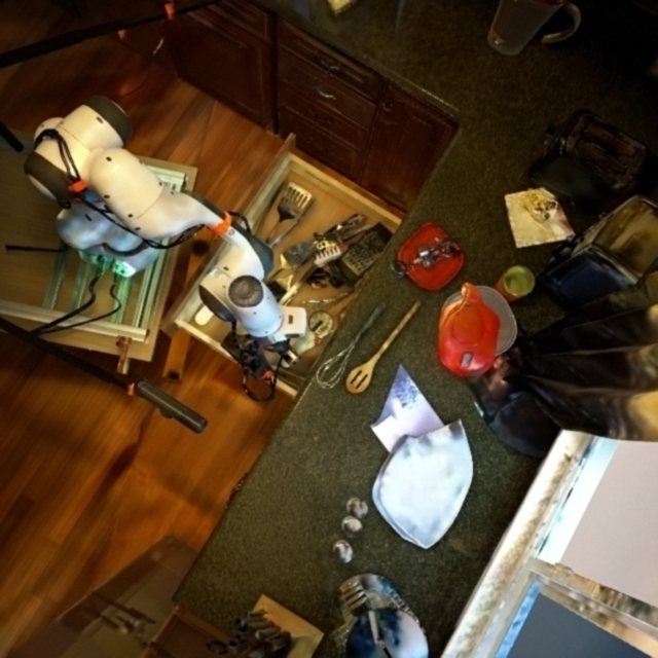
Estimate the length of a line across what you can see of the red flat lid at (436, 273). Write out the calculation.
Real size ≈ 13.6 cm
Edge pixels: (412, 279), (460, 268)
Size in the image = sqrt((460 - 412)^2 + (279 - 268)^2) = 49 px
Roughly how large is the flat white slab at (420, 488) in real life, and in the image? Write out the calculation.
Real size ≈ 31.0 cm
Edge pixels: (398, 533), (453, 422)
Size in the image = sqrt((453 - 398)^2 + (533 - 422)^2) = 124 px
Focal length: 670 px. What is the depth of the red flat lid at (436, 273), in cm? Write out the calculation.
Distance from the camera = focal length * real size / size in the image = 670 * 13.6 / 49 = 186.0 cm
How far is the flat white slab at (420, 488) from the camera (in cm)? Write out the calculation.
Distance from the camera = focal length * real size / size in the image = 670 * 31.0 / 124 = 167.5 cm
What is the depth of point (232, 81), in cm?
249.1
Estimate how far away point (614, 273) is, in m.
1.493
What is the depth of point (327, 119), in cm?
239.1
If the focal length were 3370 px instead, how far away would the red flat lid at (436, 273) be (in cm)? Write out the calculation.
Distance from the camera = focal length * real size / size in the image = 3370 * 13.6 / 49 = 935.3 cm
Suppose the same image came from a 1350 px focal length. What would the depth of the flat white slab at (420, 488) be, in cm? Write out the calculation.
Distance from the camera = focal length * real size / size in the image = 1350 * 31.0 / 124 = 337.5 cm
